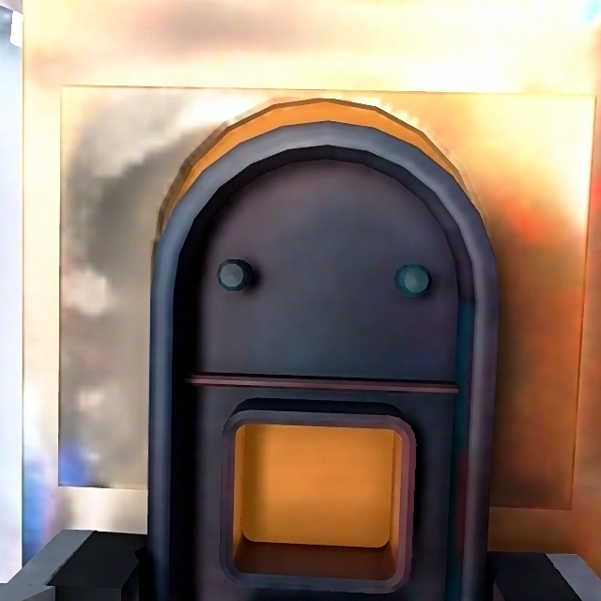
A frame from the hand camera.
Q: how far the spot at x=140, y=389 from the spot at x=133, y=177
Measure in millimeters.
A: Approximately 33 mm
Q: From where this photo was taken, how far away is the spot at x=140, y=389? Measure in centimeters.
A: Approximately 8.6 cm
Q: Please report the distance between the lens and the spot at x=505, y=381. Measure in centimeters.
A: Approximately 8.3 cm
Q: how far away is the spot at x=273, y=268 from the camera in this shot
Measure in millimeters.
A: Approximately 84 mm
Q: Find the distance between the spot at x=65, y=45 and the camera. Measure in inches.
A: Approximately 3.6 in
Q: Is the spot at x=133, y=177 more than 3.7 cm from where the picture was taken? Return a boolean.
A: True
